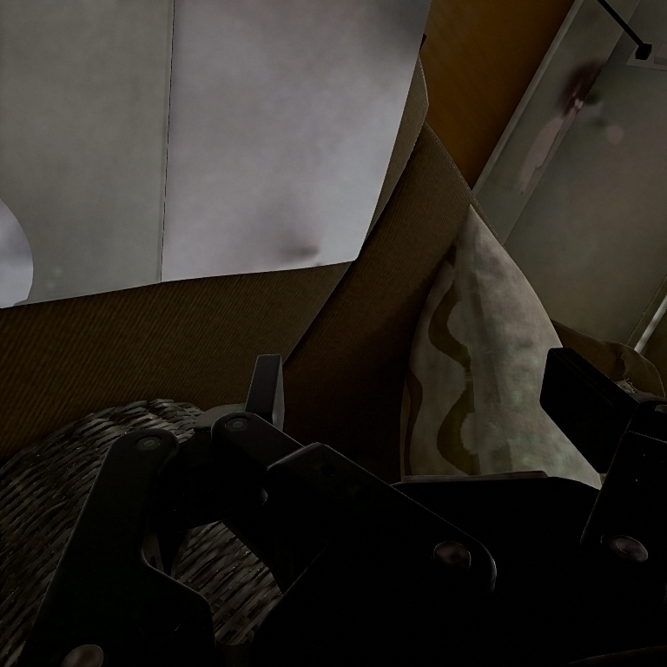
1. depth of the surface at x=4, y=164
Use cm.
It's roughly 18.5 cm from the lens.
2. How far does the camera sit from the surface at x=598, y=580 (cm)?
6.9 cm.
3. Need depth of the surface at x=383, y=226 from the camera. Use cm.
Its depth is about 42.9 cm.
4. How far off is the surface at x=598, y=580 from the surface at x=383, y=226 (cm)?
I get 38.2 cm.
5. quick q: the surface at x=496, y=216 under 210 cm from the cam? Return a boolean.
true
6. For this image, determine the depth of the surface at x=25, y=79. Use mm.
177 mm.
